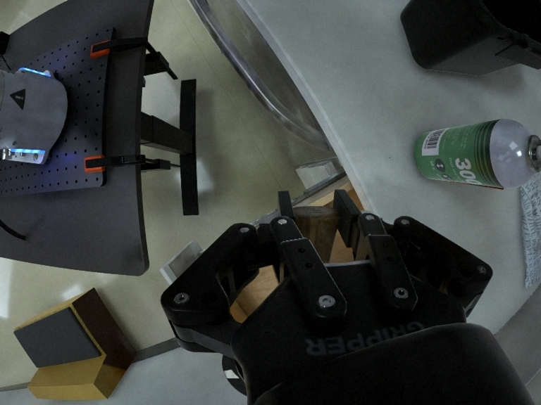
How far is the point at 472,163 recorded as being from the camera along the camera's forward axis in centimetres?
18.6

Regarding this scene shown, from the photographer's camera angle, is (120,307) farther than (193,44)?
Yes

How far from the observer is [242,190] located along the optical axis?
1.16m

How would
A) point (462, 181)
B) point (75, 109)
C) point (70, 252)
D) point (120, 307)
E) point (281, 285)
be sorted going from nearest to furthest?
1. point (281, 285)
2. point (462, 181)
3. point (75, 109)
4. point (70, 252)
5. point (120, 307)

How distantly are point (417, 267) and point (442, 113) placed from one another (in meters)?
0.29

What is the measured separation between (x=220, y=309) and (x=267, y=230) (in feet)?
0.19

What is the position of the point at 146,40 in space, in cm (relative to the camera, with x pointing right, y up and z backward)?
(-21.1, 27.6, -33.6)

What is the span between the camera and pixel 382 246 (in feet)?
0.31

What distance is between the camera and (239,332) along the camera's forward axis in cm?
6.9

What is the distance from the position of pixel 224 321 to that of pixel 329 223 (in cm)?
9.3

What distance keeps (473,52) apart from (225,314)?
35.5cm

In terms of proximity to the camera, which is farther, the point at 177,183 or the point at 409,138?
the point at 177,183

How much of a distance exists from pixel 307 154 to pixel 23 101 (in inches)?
23.02

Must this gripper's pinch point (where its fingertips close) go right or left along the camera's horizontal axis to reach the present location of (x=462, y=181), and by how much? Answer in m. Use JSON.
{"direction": "right", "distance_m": 0.183}

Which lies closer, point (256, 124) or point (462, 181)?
point (462, 181)

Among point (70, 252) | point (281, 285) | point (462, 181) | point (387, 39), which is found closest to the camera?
point (281, 285)

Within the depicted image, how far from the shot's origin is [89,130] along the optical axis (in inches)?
13.57

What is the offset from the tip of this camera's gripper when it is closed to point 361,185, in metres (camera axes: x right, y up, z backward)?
(0.087, 0.022, -0.137)

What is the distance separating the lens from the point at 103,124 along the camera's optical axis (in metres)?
0.35

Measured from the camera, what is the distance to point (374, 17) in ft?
0.91

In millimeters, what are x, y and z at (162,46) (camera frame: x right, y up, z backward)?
(-566, 820, -1074)

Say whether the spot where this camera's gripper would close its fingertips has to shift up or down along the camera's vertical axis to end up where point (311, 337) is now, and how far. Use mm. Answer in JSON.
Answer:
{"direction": "down", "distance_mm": 39}

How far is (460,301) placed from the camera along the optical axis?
0.252ft

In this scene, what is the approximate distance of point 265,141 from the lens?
1.14 metres

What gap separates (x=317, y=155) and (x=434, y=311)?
17.50 inches

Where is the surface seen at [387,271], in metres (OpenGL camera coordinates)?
(0.041, -0.024, -0.081)

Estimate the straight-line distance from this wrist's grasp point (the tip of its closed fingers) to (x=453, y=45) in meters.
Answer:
0.26
